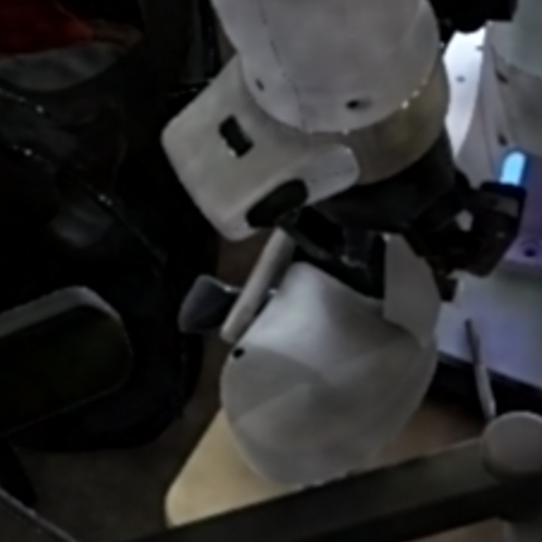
is point (x=207, y=408) behind point (x=56, y=82) depth-wise Answer: yes
Tell me how far it is between point (x=49, y=29) and point (x=473, y=363). Answer: approx. 86.2 centimeters
Order point (x=298, y=5) and point (x=473, y=363) by distance to the camera: which is closest? Answer: point (x=298, y=5)
Tell me how much more distant point (x=49, y=29) is than point (x=305, y=329). Answer: approx. 87.4 centimeters
Point (x=305, y=329) and point (x=478, y=221): distance? Answer: approx. 14.5 centimeters
Need depth of point (x=478, y=221) from the camera. Answer: approx. 87.5 centimeters
